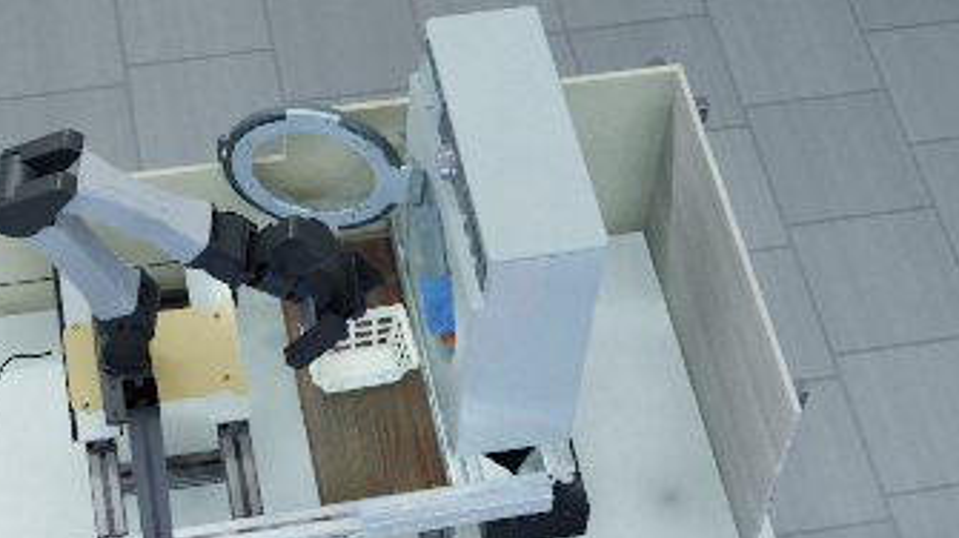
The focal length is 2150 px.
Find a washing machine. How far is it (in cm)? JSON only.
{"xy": [525, 184], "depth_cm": 251.3}
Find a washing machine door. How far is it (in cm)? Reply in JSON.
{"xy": [330, 164], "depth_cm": 283.6}
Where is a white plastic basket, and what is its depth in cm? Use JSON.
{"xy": [367, 367], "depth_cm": 292.9}
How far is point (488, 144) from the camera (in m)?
2.55
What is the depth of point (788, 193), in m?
4.22
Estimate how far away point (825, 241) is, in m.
4.16
